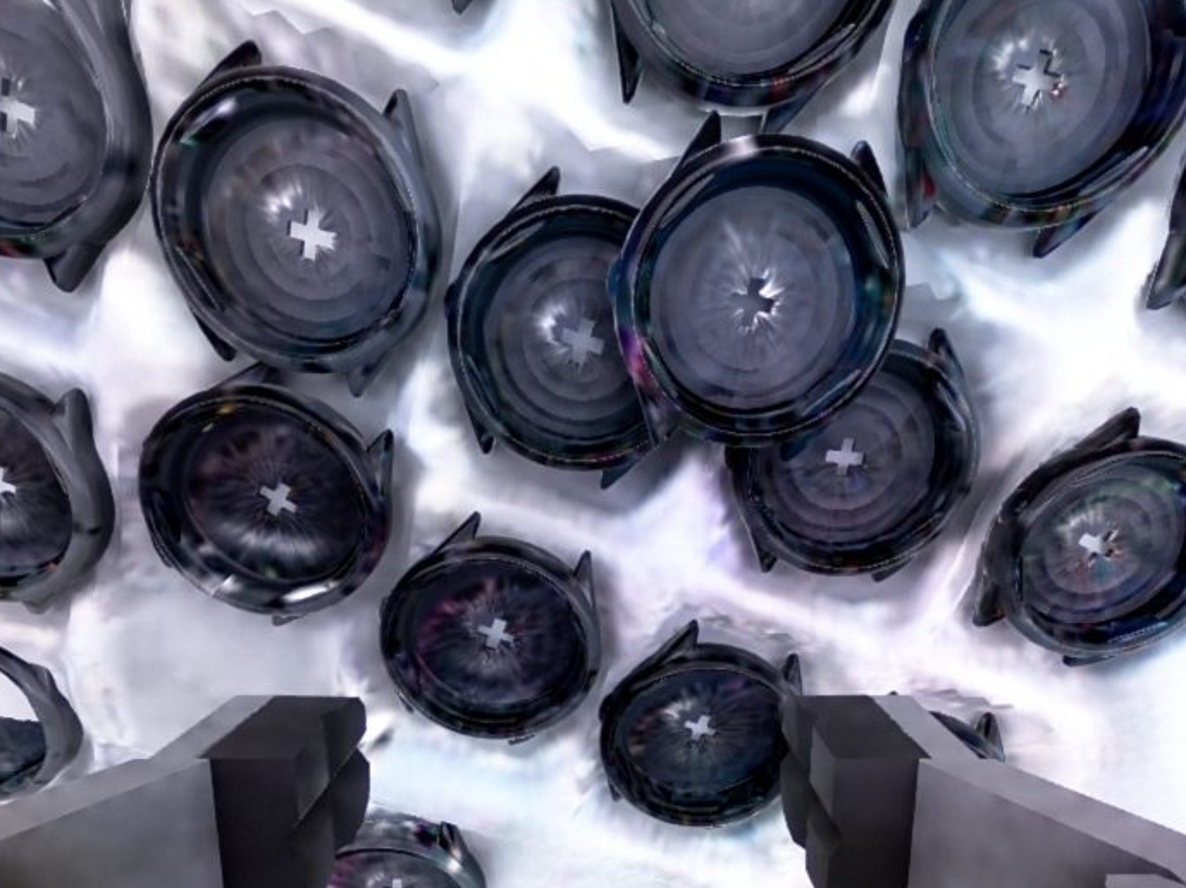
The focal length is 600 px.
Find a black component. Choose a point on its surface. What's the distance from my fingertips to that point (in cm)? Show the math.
Where the fingertips would meet: at (575, 743), depth ≈ 8.0 cm
Black component: at (759, 388), depth ≈ 10.5 cm
Forward = object depth - fingertip depth = 10.5 - 8.0 = 2.5 cm
Right of the fingertips ≈ 3.1 cm
Down from the fingertips ≈ -5.2 cm
Distance = sqrt(forward^2 + right^2 + down^2) = sqrt(2.5^2 + 3.1^2 + (-5.2)^2) = 6.5 cm
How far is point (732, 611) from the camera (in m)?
0.124
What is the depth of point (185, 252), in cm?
10.1
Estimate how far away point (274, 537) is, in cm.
12.3
